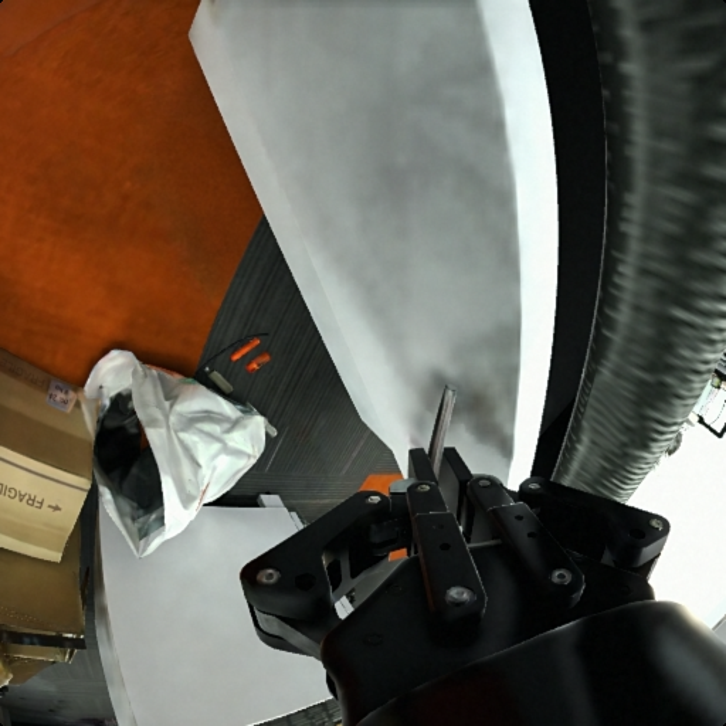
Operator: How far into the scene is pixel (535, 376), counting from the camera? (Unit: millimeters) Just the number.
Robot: 101
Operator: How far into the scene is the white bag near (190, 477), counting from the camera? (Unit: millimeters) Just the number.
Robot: 438
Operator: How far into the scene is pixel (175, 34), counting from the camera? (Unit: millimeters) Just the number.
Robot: 295
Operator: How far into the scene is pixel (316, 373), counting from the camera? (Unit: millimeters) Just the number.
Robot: 745
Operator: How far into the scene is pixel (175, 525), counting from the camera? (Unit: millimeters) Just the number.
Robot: 384
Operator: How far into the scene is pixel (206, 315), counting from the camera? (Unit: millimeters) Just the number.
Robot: 555
